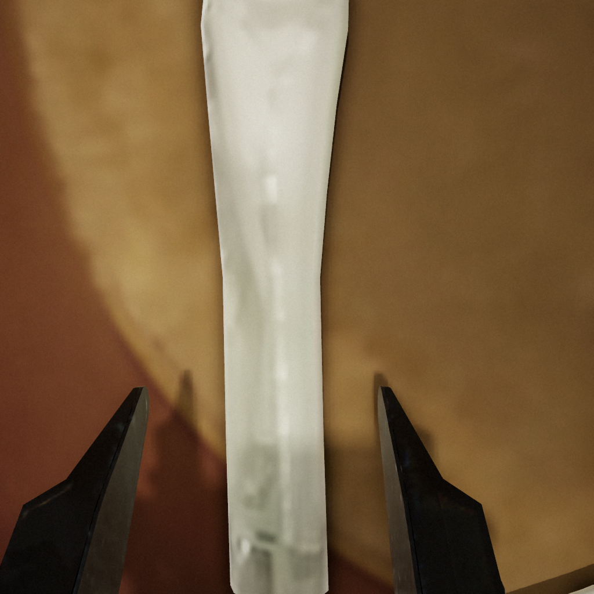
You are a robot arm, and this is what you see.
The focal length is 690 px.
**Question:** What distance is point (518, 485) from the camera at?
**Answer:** Roughly 16.8 centimeters.

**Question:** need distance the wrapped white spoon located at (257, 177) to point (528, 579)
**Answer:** Roughly 11.8 centimeters.

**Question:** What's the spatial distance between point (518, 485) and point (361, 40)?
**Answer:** Roughly 11.2 centimeters.

